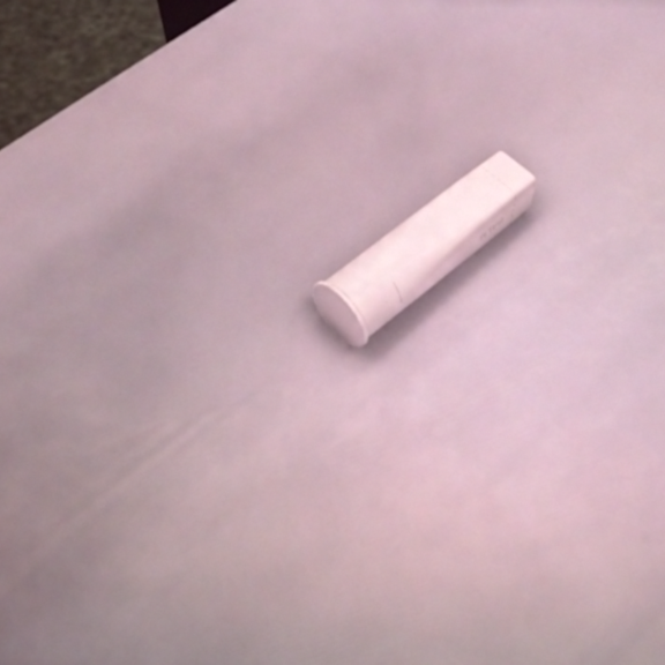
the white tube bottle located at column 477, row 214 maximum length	9.0 cm
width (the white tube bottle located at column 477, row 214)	2.3 cm
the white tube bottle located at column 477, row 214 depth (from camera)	37.9 cm
